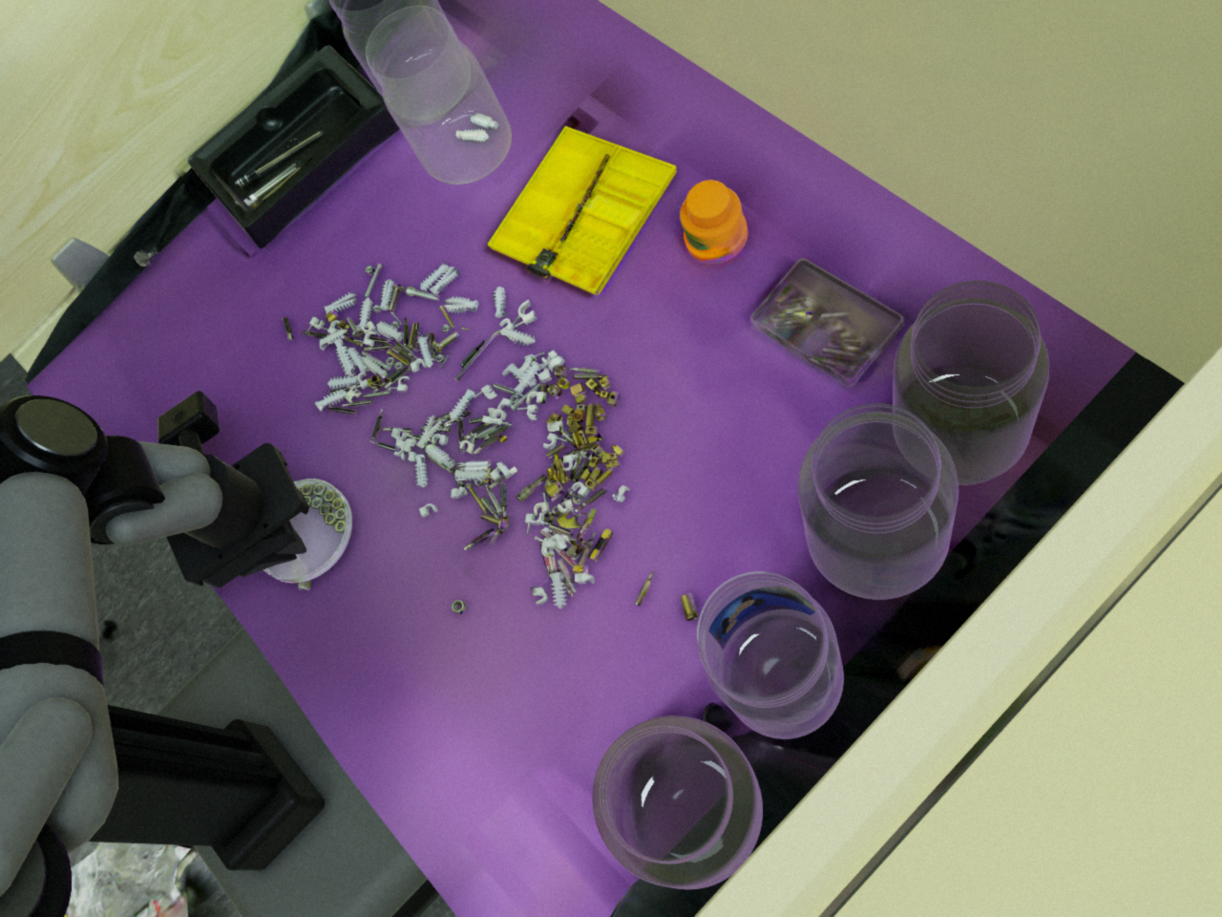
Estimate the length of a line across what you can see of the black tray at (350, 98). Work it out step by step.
Real size ≈ 18.6 cm
Edges: (222, 204), (369, 83)
Apparent size = √((369 - 222)² + (204 - 83)²) = 190 px
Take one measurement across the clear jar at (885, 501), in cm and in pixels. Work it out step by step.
Real size ≈ 9.9 cm
Edges: (799, 501), (957, 501)
Apparent size = 957 - 799 = 158 px
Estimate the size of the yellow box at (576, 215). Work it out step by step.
Real size ≈ 14.7 cm
Edges: (538, 277), (621, 145)
Apparent size = √((621 - 538)² + (277 - 145)²) = 156 px
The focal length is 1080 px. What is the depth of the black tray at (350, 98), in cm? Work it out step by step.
Distance from the camera = focal length · real size / apparent size = 1080 · 18.6 / 190 = 105.7 cm
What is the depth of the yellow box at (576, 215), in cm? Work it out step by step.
Distance from the camera = focal length · real size / apparent size = 1080 · 14.7 / 156 = 101.8 cm
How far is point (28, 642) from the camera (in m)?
0.54
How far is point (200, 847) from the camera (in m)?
1.52
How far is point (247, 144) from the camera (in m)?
1.09
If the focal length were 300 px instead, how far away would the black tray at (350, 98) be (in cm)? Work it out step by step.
Distance from the camera = focal length · real size / apparent size = 300 · 18.6 / 190 = 29.4 cm
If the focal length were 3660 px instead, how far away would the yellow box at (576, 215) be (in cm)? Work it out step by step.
Distance from the camera = focal length · real size / apparent size = 3660 · 14.7 / 156 = 344.9 cm
